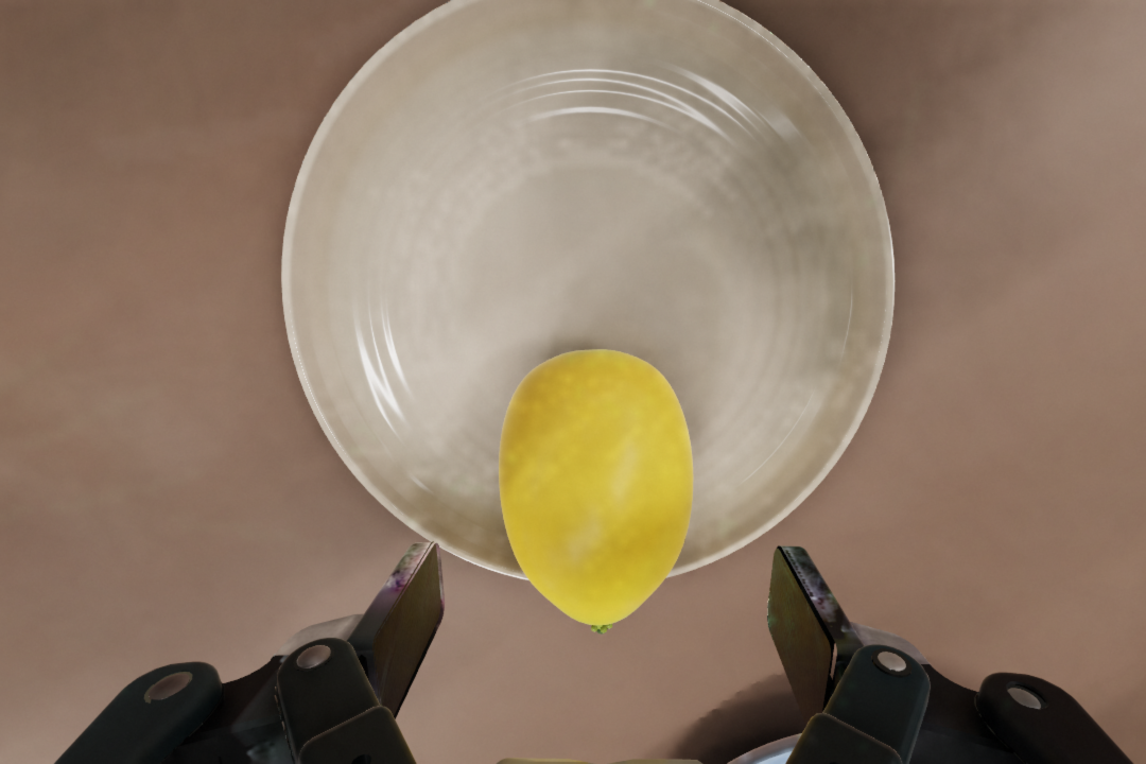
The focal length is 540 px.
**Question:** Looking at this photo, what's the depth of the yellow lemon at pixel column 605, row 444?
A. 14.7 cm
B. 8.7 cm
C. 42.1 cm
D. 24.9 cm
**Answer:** A

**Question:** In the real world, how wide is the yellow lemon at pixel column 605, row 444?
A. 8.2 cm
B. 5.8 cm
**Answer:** B

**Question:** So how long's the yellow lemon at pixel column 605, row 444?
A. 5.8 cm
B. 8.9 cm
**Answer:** B

